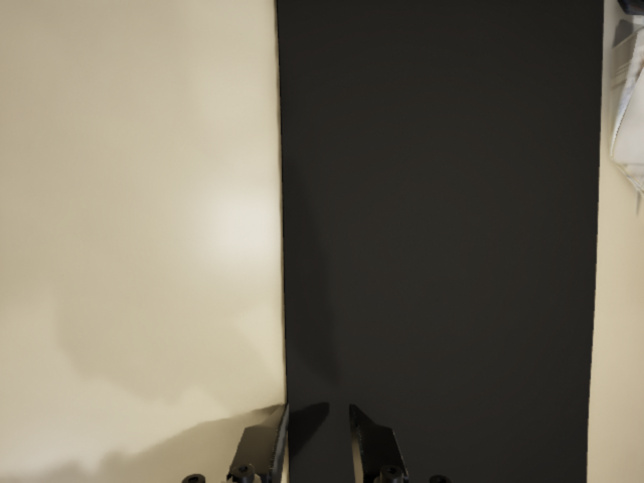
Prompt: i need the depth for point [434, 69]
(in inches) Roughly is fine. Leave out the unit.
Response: 8

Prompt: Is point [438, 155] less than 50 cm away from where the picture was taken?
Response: Yes

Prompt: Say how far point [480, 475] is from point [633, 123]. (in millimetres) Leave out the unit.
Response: 297

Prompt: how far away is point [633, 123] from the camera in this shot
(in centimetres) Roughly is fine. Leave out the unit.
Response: 32

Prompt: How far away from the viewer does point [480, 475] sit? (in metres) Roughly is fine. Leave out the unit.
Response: 0.25

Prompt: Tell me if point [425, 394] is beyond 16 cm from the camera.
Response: Yes

